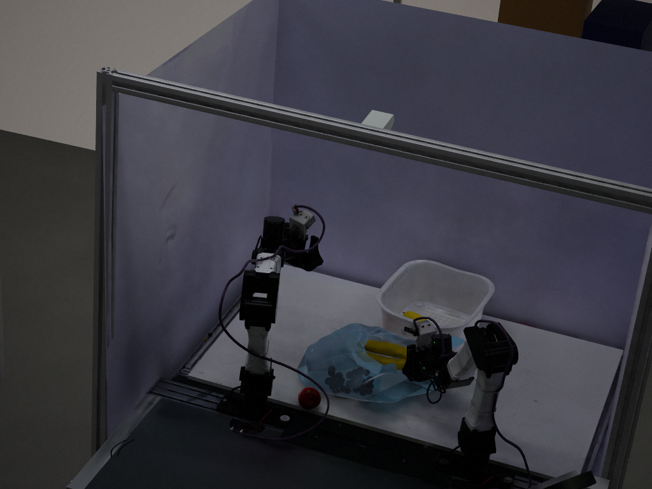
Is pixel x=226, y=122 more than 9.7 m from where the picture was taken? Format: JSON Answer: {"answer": false}
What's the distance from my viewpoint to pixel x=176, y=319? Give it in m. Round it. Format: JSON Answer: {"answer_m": 4.0}
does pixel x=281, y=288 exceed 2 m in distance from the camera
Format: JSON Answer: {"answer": true}
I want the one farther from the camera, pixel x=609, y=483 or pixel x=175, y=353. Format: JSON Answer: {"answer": "pixel x=175, y=353"}
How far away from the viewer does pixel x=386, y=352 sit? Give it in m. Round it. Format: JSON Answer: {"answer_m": 4.0}
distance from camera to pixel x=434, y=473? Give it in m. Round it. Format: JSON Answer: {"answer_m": 3.7}
